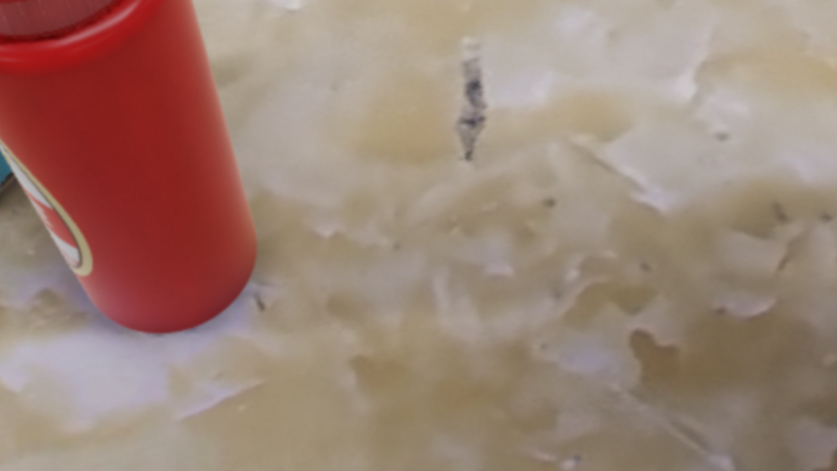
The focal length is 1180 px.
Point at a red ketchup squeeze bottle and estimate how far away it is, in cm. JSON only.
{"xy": [124, 102], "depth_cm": 21.1}
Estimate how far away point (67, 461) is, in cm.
28.2
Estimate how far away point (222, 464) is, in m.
0.278
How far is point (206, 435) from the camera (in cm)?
28.1
